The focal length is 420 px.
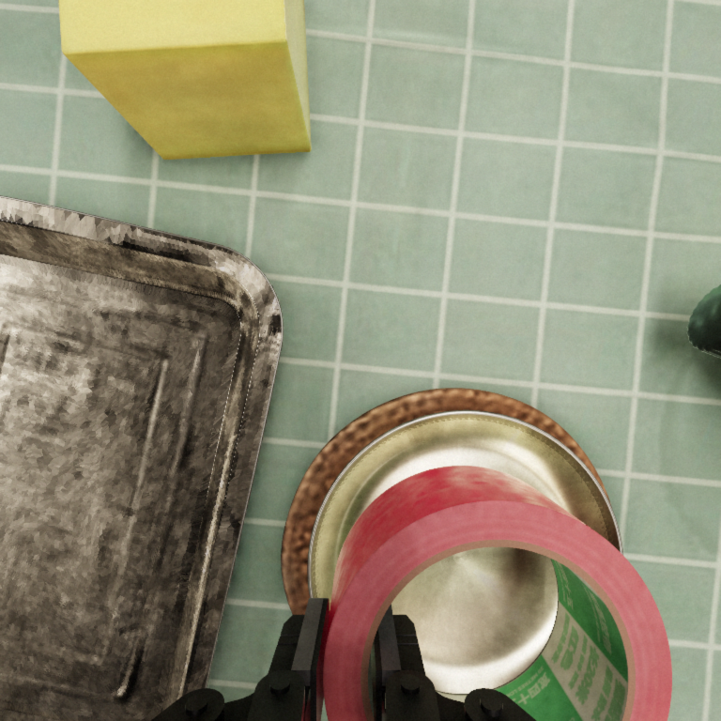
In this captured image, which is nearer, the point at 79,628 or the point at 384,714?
the point at 384,714

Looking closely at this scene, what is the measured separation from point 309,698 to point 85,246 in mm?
192

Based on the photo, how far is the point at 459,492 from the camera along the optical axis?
0.132 m

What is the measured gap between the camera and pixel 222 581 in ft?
0.594

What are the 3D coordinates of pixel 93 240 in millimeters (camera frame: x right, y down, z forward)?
(-116, -52, 182)

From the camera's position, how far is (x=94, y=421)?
19.8 centimetres

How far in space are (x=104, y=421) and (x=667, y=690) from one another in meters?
0.233

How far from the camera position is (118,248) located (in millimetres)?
183

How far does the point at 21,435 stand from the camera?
19.8 cm

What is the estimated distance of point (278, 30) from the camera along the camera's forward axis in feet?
0.432

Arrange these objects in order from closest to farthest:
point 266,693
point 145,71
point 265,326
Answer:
point 266,693, point 145,71, point 265,326

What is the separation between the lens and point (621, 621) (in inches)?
4.77

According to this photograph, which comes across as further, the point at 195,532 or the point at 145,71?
the point at 195,532

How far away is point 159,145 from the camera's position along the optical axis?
0.612ft

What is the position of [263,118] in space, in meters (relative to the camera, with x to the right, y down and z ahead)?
(-0.040, -0.099, 0.172)

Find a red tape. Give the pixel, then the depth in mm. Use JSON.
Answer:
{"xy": [608, 599], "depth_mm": 121}

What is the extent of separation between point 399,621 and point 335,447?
3.06 inches

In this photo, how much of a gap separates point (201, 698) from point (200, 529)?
0.108 metres
